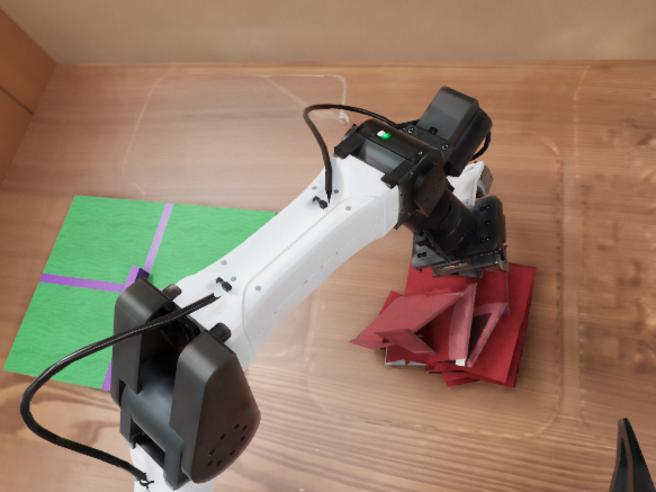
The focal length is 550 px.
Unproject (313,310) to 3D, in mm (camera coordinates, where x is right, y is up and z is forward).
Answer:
(-20, -89, 765)

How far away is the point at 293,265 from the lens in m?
0.381

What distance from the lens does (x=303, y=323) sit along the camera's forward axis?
761 mm

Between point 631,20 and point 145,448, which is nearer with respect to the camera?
point 145,448

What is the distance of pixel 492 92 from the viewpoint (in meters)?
0.827

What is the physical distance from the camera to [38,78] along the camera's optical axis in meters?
1.080

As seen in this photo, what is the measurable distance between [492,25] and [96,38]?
689 millimetres

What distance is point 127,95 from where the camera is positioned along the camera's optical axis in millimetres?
1031

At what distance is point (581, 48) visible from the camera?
0.790 m

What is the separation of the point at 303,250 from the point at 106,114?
781 mm

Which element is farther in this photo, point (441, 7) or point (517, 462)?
point (441, 7)

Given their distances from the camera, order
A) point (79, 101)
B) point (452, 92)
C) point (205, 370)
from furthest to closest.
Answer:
point (79, 101), point (452, 92), point (205, 370)

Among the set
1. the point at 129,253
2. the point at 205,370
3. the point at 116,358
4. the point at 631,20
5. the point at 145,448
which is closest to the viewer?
the point at 205,370

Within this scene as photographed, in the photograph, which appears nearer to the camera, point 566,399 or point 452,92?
point 452,92

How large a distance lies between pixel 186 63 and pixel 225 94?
11.9cm

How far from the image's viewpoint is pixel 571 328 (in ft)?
2.175

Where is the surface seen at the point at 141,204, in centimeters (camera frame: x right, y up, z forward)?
(-29.4, 6.5, 89.3)

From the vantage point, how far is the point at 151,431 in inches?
15.27

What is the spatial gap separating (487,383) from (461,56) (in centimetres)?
50.2

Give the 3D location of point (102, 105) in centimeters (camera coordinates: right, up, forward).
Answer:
(-40.8, 25.5, 103.7)

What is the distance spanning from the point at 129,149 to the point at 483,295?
2.156 ft

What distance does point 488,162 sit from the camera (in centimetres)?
78.3

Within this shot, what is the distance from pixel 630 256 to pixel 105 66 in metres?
0.961
